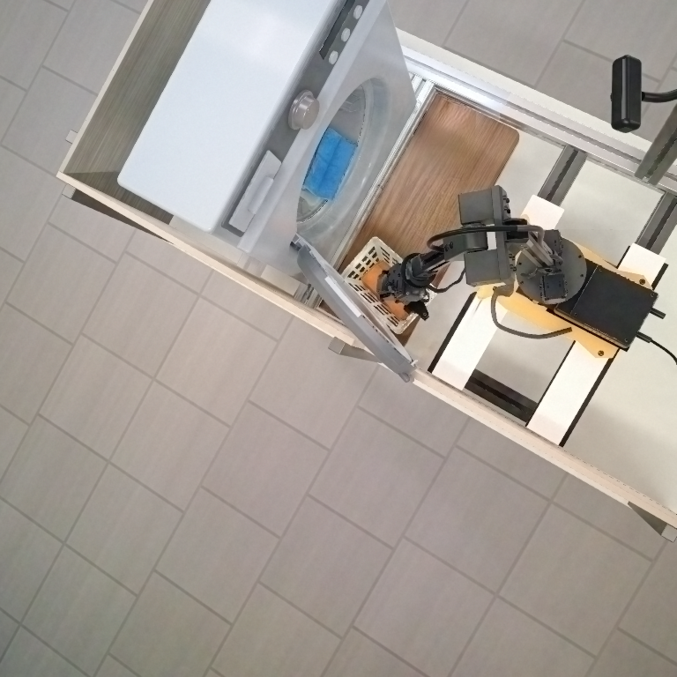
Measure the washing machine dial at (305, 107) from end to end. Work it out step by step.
Real size ~ 4.8 cm
Endpoints: (295, 129), (312, 93)
Size in the image = sqrt((312 - 295)**2 + (129 - 93)**2) = 40 px
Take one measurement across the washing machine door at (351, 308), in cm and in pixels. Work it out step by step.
Real size ~ 25.3 cm
Endpoints: (298, 250), (414, 378)
Size in the image = sqrt((414 - 298)**2 + (378 - 250)**2) = 173 px
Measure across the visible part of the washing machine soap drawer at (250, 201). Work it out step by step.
Real size ~ 9.9 cm
Endpoints: (236, 228), (275, 156)
Size in the image = sqrt((275 - 236)**2 + (228 - 156)**2) = 82 px
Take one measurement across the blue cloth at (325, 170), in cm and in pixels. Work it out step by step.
Real size ~ 10.5 cm
Endpoints: (315, 195), (341, 136)
Size in the image = sqrt((341 - 315)**2 + (195 - 136)**2) = 64 px
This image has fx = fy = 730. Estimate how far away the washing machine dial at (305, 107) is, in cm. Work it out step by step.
Distance = focal length * real size / size in the image = 730 * 4.8 / 40 = 87.6 cm
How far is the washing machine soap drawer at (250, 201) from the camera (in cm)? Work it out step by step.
Distance = focal length * real size / size in the image = 730 * 9.9 / 82 = 88.1 cm
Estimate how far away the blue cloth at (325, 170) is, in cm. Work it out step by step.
Distance = focal length * real size / size in the image = 730 * 10.5 / 64 = 119.8 cm
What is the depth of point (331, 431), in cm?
218.2
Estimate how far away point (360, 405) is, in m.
2.17
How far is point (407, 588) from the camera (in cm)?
210.2
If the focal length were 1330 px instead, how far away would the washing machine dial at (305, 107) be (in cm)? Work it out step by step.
Distance = focal length * real size / size in the image = 1330 * 4.8 / 40 = 159.6 cm
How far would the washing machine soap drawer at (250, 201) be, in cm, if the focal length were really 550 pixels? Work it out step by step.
Distance = focal length * real size / size in the image = 550 * 9.9 / 82 = 66.4 cm
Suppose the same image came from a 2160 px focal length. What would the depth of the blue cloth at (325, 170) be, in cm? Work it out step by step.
Distance = focal length * real size / size in the image = 2160 * 10.5 / 64 = 354.4 cm
